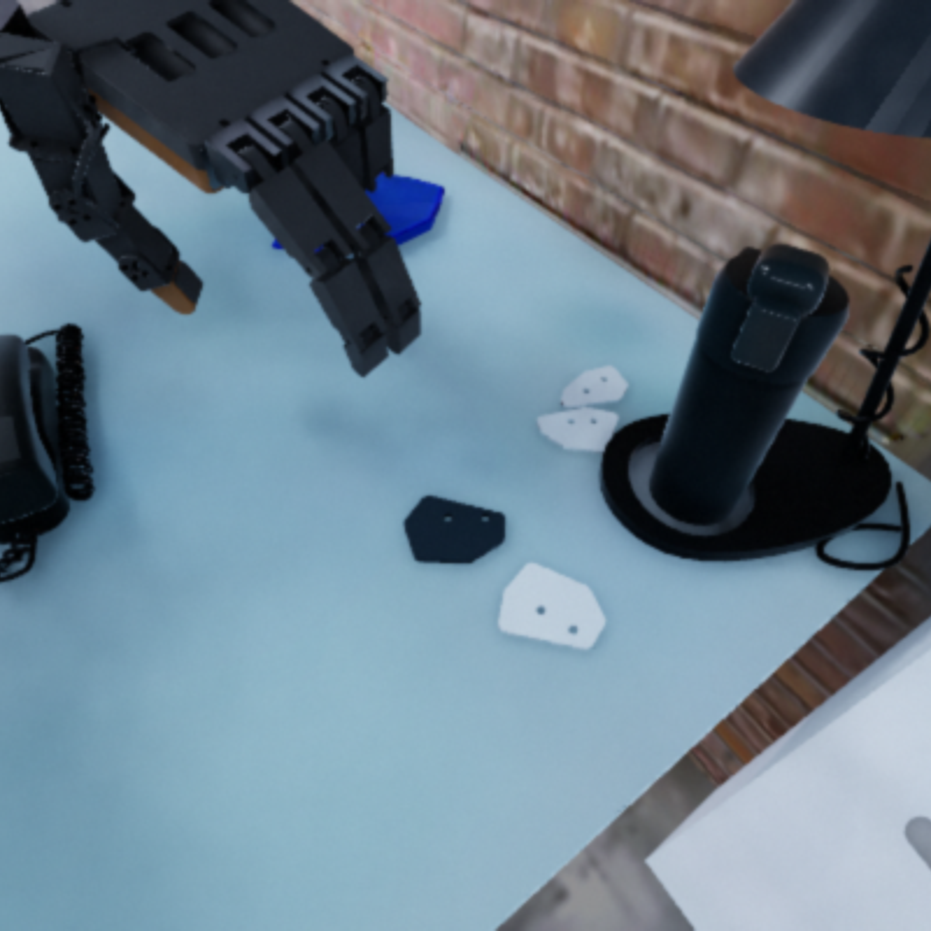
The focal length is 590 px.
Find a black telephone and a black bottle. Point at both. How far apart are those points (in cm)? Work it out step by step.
Black telephone: at (5, 464), depth ≈ 34.7 cm
Black bottle: at (725, 413), depth ≈ 35.9 cm
Difference across the image ≈ 42.8 cm
Depth difference = 35.9 − 34.7 = 1.2 cm
Total distance = √(difference across the image² + depth difference²) = √(42.8² + 1.2²) = 42.8 cm
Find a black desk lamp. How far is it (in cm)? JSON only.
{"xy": [911, 50], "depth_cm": 23.1}
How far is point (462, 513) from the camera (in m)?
0.435
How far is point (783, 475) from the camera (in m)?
0.484
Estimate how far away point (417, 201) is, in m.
0.752
